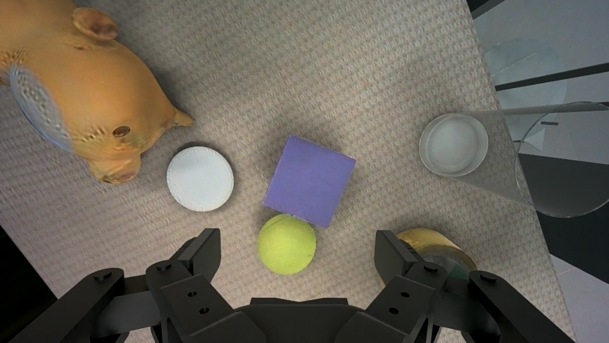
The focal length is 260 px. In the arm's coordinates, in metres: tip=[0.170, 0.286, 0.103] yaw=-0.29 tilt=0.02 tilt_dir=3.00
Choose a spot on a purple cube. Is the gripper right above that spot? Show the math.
Purple cube: pixel (307, 172)
Going straight down, the gripper lands at: (300, 194)
Error right in the picture ≈ 0.006 m
Error up in the picture ≈ 0.022 m
Picture right, in the arm's axes = (cos(yaw), sin(yaw)) = (cos(-0.29), sin(-0.29)) = (0.958, -0.286)
Picture up, in the arm's axes = (-sin(yaw), cos(yaw)) = (0.286, 0.958)
Move = error right × picture right + error up × picture up = 0.006 × (0.958, -0.286) + 0.022 × (0.286, 0.958) = (0.012, 0.019) m
Target = tip + move = (0.170, 0.286) + (0.012, 0.019) = (0.182, 0.305) m
Distance to move = √(0.012² + 0.019²) = 0.022 m
Lined up (within 0.02 m)? 0.022 ≥ 0.02, so no
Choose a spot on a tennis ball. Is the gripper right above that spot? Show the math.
Tennis ball: pixel (285, 250)
Going straight down, the gripper lands at: (300, 194)
Error right in the picture ≈ -0.013 m
Error up in the picture ≈ -0.061 m
Picture right, in the arm's axes = (cos(yaw), sin(yaw)) = (cos(-0.29), sin(-0.29)) = (0.958, -0.286)
Picture up, in the arm's axes = (-sin(yaw), cos(yaw)) = (0.286, 0.958)
Move = error right × picture right + error up × picture up = -0.013 × (0.958, -0.286) + (-0.061) × (0.286, 0.958) = (-0.030, -0.055) m
Target = tip + move = (0.170, 0.286) + (-0.030, -0.055) = (0.140, 0.231) m
Distance to move = √((-0.030)² + (-0.055)²) = 0.063 m
Lined up (within 0.02 m)? 0.063 ≥ 0.02, so no
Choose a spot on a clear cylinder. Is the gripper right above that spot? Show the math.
Clear cylinder: pixel (542, 171)
Going straight down, the gripper lands at: (300, 194)
Error right in the picture ≈ 0.209 m
Error up in the picture ≈ 0.031 m
Picture right, in the arm's axes = (cos(yaw), sin(yaw)) = (cos(-0.29), sin(-0.29)) = (0.958, -0.286)
Picture up, in the arm's axes = (-sin(yaw), cos(yaw)) = (0.286, 0.958)
Move = error right × picture right + error up × picture up = 0.209 × (0.958, -0.286) + 0.031 × (0.286, 0.958) = (0.209, -0.030) m
Target = tip + move = (0.170, 0.286) + (0.209, -0.030) = (0.379, 0.256) m
Distance to move = √(0.209² + (-0.030)²) = 0.211 m
Lined up (within 0.02 m)? 0.211 ≥ 0.02, so no
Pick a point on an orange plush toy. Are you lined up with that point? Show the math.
Orange plush toy: pixel (121, 101)
Going straight down, the gripper lands at: (300, 194)
Error right in the picture ≈ -0.151 m
Error up in the picture ≈ 0.081 m
Picture right, in the arm's axes = (cos(yaw), sin(yaw)) = (cos(-0.29), sin(-0.29)) = (0.958, -0.286)
Picture up, in the arm's axes = (-sin(yaw), cos(yaw)) = (0.286, 0.958)
Move = error right × picture right + error up × picture up = -0.151 × (0.958, -0.286) + 0.081 × (0.286, 0.958) = (-0.121, 0.121) m
Target = tip + move = (0.170, 0.286) + (-0.121, 0.121) = (0.049, 0.407) m
Distance to move = √((-0.121)² + 0.121²) = 0.171 m
Lined up (within 0.02 m)? 0.171 ≥ 0.02, so no
